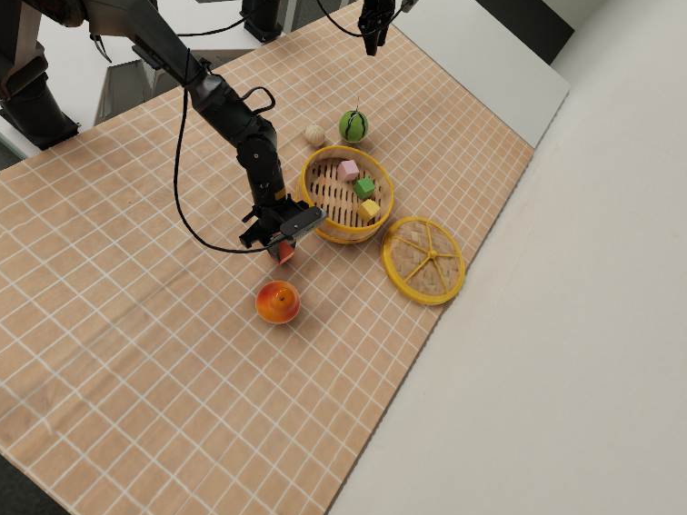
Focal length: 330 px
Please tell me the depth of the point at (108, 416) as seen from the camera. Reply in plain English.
The depth is 50.0 centimeters.
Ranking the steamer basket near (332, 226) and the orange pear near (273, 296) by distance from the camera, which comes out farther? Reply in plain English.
Probably the steamer basket.
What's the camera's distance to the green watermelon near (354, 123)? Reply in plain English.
That's 80.3 centimeters.
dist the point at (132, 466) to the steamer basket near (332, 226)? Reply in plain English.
Close to 51.1 centimeters.
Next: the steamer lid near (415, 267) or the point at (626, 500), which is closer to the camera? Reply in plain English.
The point at (626, 500) is the nearer one.
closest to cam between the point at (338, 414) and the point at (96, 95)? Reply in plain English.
Should be the point at (338, 414).
